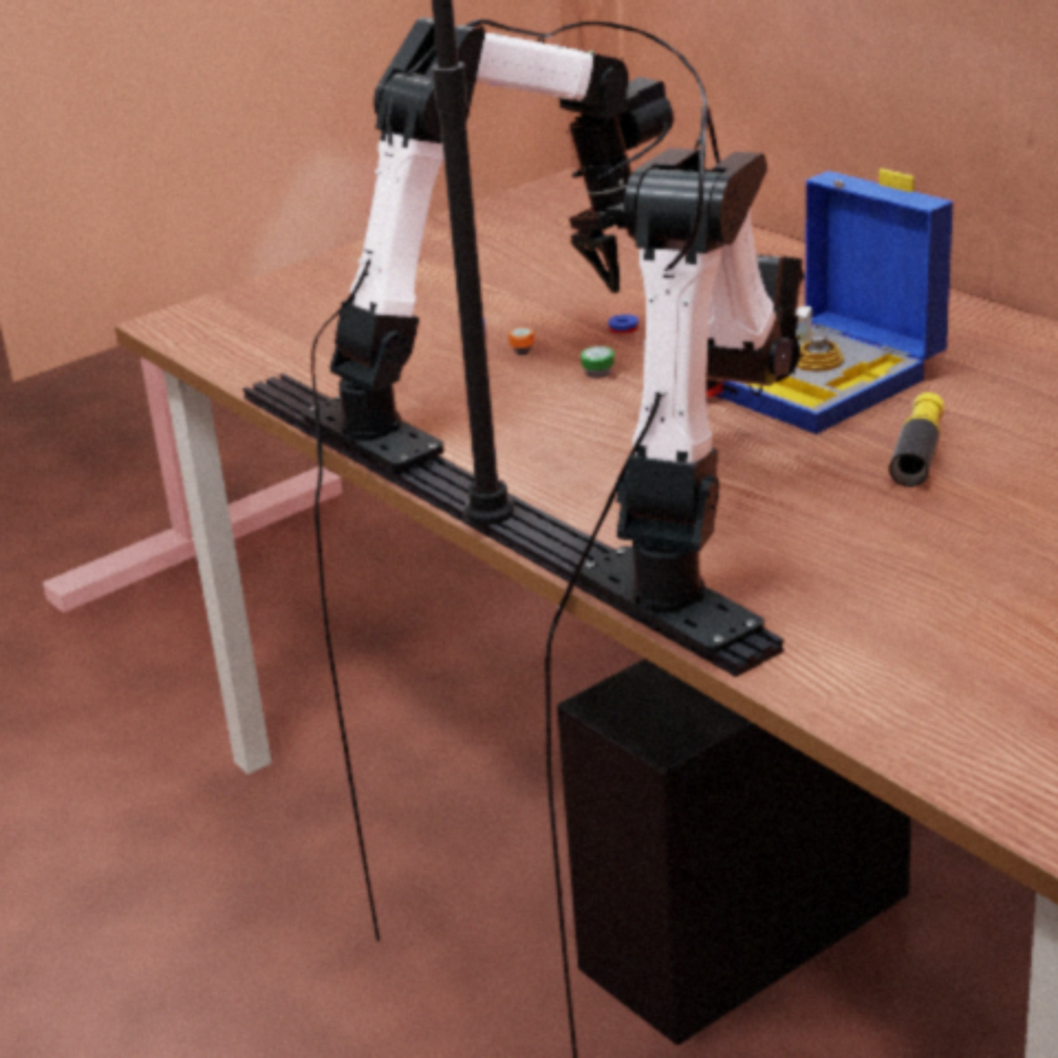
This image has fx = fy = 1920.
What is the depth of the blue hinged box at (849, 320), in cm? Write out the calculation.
Real size ≈ 31.1 cm
Opposite edges: (800, 427), (914, 185)
Size in pixels = √((914 − 800)² + (427 − 185)²) = 268 px
Distance from the camera = focal length × real size ÷ size in pixels = 1920 × 31.1 ÷ 268 = 222.8 cm
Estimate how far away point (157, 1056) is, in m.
2.451
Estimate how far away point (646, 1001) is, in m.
2.376
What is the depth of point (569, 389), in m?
2.312
